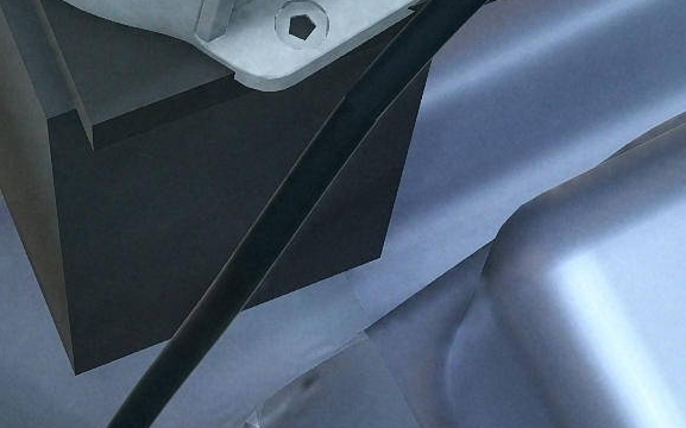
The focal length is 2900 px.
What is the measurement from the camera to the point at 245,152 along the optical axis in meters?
1.02

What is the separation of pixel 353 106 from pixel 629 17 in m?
0.56

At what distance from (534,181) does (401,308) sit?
0.25m

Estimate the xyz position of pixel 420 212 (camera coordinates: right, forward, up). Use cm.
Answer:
(3.4, 127.3, 0.1)

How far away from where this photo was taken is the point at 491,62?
127.6 cm

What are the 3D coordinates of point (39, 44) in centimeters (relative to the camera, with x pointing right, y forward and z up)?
(-9.6, 91.3, 5.3)

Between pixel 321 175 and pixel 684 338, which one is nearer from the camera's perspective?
pixel 321 175

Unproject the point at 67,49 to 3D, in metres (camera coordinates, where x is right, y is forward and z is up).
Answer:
(-0.084, 0.887, 0.050)

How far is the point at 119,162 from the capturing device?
0.98 metres

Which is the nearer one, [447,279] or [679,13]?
[447,279]

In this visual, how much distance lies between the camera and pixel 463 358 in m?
0.97

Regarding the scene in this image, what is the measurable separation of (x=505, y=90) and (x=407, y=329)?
258mm

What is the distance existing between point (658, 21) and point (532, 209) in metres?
0.42

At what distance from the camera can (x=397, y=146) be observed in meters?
1.09

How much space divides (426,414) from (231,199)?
0.361ft

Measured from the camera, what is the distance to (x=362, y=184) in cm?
112.5

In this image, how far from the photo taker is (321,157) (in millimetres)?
755

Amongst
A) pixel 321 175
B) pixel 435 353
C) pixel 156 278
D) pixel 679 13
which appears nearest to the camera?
pixel 321 175

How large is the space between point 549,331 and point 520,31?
0.43 m

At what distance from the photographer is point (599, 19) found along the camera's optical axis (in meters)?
1.28

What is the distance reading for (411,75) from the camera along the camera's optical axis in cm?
74.5

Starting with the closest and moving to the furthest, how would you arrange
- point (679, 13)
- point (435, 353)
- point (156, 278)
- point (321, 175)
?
point (321, 175) < point (435, 353) < point (156, 278) < point (679, 13)

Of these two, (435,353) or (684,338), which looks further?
(435,353)
